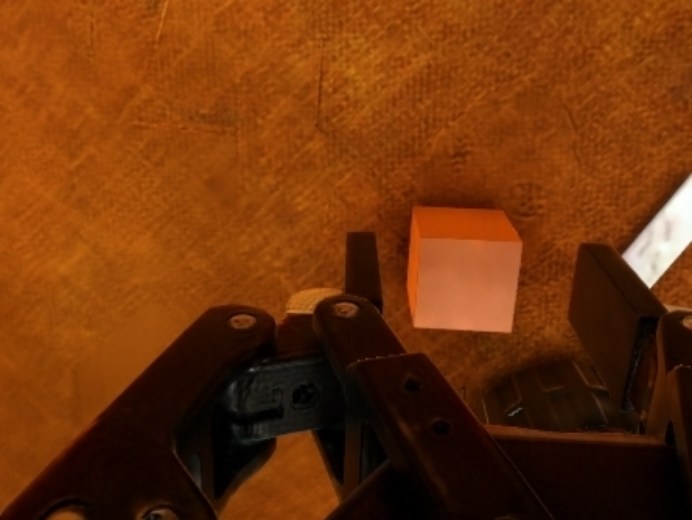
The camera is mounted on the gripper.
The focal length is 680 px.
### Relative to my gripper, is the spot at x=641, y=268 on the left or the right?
Right.

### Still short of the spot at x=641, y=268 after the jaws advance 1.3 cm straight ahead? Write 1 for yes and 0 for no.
1

